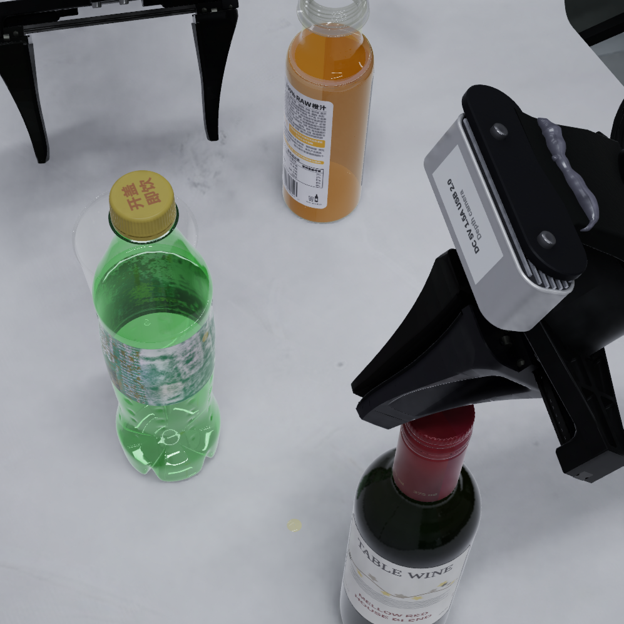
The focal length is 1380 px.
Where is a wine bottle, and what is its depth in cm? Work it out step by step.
Location: (388, 541)
Opposite edges: (349, 533), (468, 555)
Size in the image = sqrt((468 - 349)**2 + (555 - 533)**2) = 121 px
True size ~ 5.9 cm
Distance from the camera = focal length * true size / size in the image = 1380 * 5.9 / 121 = 67.3 cm
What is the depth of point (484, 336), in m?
0.503
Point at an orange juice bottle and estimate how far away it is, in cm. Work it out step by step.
Location: (324, 166)
Opposite edges: (284, 110), (369, 112)
Size in the image = sqrt((369 - 284)**2 + (112 - 110)**2) = 85 px
True size ~ 5.3 cm
Distance from the camera = focal length * true size / size in the image = 1380 * 5.3 / 85 = 86.0 cm
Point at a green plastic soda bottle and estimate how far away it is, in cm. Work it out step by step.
Location: (155, 395)
Opposite edges: (102, 351), (215, 337)
Size in the image = sqrt((215 - 102)**2 + (351 - 337)**2) = 114 px
True size ~ 6.0 cm
Distance from the camera = focal length * true size / size in the image = 1380 * 6.0 / 114 = 72.6 cm
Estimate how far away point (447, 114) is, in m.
0.969
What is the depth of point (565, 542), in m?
0.806
